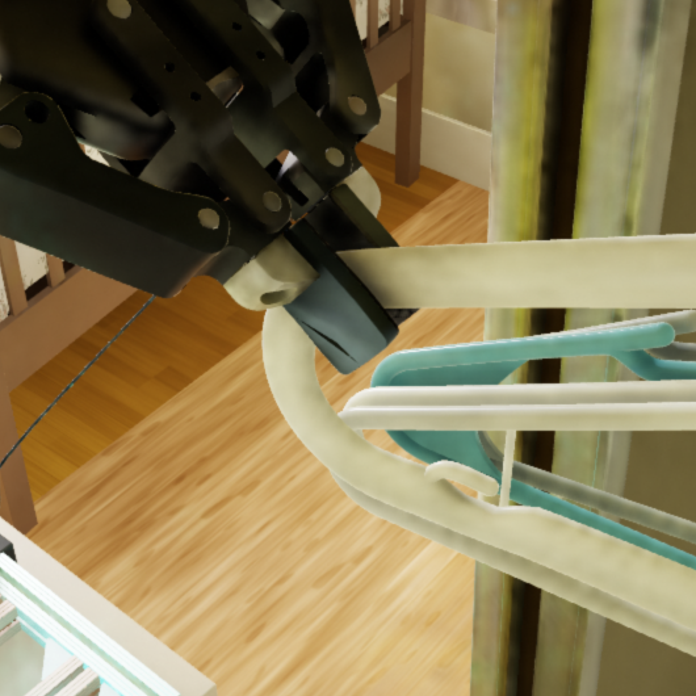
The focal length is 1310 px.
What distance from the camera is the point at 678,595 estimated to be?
319 mm

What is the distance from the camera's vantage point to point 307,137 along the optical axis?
32.5 centimetres

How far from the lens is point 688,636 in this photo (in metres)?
0.366

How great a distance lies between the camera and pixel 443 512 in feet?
1.154

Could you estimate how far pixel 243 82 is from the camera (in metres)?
0.322

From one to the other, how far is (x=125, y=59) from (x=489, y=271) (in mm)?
98

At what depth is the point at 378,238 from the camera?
32.8cm

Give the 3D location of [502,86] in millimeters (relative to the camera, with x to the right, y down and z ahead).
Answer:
(74, -125, 632)

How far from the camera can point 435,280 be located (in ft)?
1.017

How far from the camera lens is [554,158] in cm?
65.4

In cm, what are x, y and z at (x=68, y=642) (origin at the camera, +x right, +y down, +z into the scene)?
(-27.9, 29.4, 129.8)

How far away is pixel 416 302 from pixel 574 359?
0.414 m

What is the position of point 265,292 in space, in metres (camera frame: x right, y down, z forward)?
(-0.020, -0.013, 0.314)

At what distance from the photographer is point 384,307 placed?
1.072 ft
